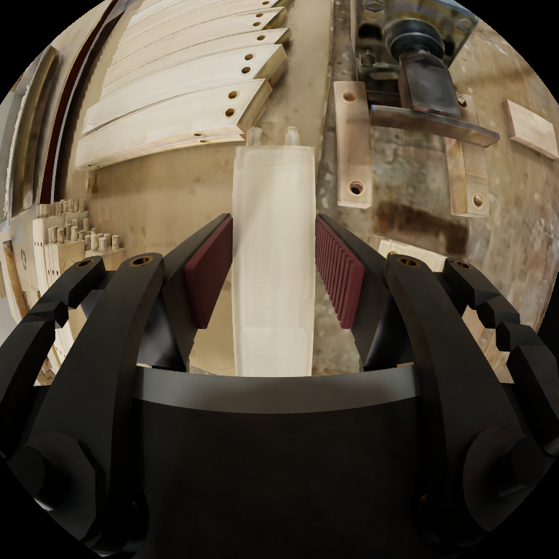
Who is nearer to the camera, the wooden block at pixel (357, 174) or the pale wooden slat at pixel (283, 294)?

the pale wooden slat

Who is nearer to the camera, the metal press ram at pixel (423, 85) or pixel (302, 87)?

the metal press ram at pixel (423, 85)

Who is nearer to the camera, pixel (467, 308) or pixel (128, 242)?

pixel (467, 308)

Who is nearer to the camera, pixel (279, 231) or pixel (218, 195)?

pixel (279, 231)

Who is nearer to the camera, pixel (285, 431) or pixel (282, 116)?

pixel (285, 431)

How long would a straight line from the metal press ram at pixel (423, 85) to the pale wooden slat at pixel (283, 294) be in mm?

165 millimetres

